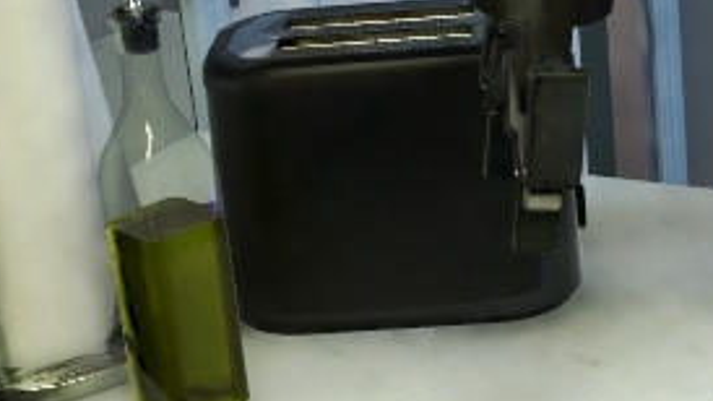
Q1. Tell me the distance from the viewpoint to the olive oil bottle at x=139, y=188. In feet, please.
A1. approximately 3.7 ft

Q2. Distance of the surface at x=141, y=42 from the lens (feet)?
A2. approximately 3.7 ft

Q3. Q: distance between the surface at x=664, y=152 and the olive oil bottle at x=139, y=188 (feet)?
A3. approximately 5.3 ft

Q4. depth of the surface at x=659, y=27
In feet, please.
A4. approximately 8.5 ft

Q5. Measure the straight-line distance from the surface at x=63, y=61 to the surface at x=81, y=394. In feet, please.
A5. approximately 0.7 ft

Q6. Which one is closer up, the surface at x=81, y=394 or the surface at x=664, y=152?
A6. the surface at x=81, y=394

